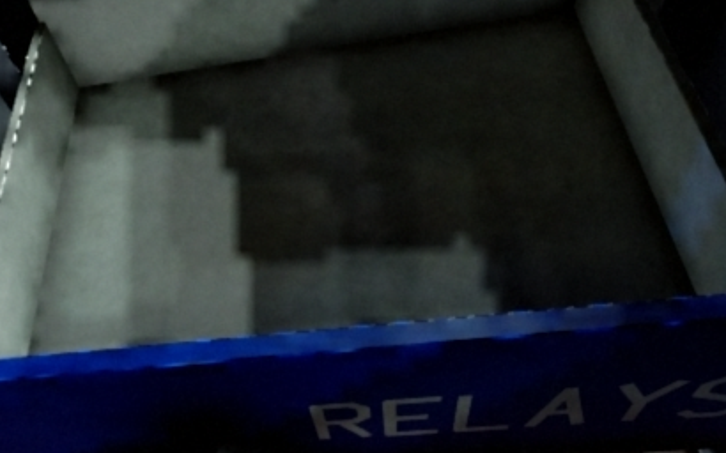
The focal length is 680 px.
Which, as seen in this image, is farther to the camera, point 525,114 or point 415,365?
point 525,114

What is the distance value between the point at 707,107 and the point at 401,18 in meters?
0.088

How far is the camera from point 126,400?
0.108m

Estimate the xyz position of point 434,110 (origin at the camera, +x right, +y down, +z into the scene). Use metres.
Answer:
(0.019, -0.032, 0.201)

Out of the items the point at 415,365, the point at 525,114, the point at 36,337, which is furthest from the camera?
the point at 525,114

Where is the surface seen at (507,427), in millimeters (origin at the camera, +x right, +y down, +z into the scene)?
(26, 37, 130)

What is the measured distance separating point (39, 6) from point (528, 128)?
145 millimetres

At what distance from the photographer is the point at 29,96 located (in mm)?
180

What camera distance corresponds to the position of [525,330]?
100mm

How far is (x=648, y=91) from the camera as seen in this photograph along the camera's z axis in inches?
6.96

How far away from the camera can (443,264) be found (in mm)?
171

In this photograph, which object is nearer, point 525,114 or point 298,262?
point 298,262

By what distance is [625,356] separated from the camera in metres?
0.108

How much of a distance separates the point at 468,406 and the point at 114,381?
60 millimetres

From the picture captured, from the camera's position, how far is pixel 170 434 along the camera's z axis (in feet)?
0.402

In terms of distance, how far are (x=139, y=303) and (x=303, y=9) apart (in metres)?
0.101

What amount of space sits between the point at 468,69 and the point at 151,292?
0.367 ft

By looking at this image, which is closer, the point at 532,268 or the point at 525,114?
the point at 532,268

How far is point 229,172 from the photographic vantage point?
192mm

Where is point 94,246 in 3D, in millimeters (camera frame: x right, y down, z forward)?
(-74, 6, 180)

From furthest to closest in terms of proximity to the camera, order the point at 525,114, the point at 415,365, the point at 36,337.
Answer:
1. the point at 525,114
2. the point at 36,337
3. the point at 415,365

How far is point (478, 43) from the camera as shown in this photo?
216 mm

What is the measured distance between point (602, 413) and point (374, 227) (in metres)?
0.072
